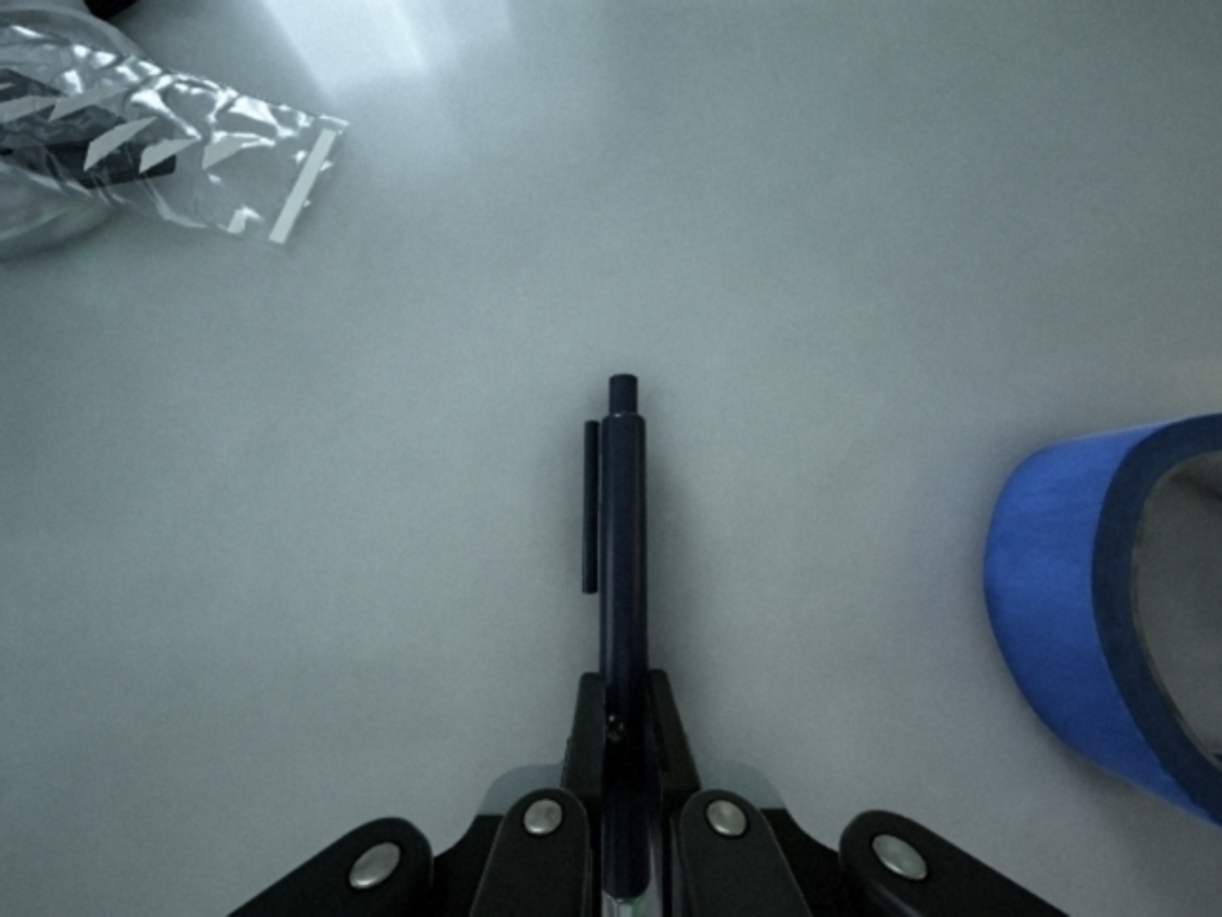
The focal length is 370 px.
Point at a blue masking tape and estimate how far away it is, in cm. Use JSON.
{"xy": [1047, 608], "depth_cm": 8.8}
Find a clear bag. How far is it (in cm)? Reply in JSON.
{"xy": [128, 106], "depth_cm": 11.3}
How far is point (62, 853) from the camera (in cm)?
9.5
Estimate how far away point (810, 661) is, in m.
0.10
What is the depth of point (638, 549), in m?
0.09
